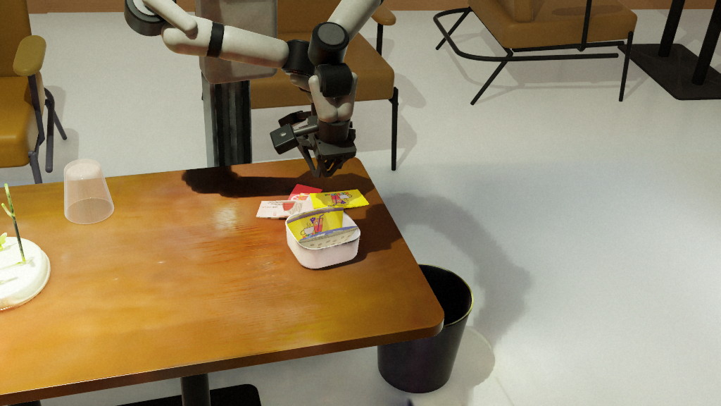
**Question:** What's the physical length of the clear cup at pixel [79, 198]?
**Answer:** 0.13 meters

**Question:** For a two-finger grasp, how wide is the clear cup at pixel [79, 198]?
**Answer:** 0.08 meters

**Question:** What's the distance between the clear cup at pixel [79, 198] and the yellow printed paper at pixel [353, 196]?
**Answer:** 0.55 meters

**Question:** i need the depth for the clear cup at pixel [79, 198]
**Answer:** 1.50 meters

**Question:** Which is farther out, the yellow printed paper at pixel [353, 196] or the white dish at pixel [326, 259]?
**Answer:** the yellow printed paper

